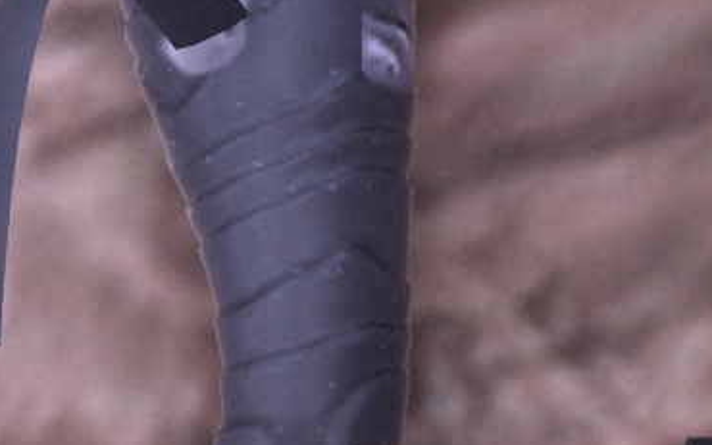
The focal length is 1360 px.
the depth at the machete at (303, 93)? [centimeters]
Around 18.9 cm.
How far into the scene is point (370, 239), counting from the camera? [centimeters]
It's 19.5 cm away.
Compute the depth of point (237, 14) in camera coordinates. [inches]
Looks like 7.3 in.
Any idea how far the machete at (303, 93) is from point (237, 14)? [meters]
Somewhere around 0.014 m.
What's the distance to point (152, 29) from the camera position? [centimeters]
It's about 19.6 cm away.
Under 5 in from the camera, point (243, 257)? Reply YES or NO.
NO
